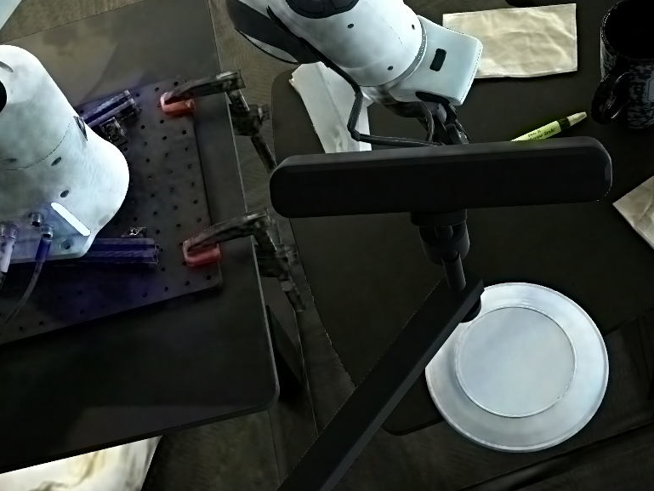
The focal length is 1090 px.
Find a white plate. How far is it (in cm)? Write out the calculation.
Location: (491, 373)
Edge pixels: (472, 441), (574, 303)
Size in the image = sqrt((574 - 472)**2 + (441 - 303)**2) = 172 px
Real size ~ 18.9 cm
Depth = focal length * real size / size in the image = 1090 * 18.9 / 172 = 119.8 cm
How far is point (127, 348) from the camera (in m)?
1.22
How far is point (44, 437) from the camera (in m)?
1.20
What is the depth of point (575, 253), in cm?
121.6
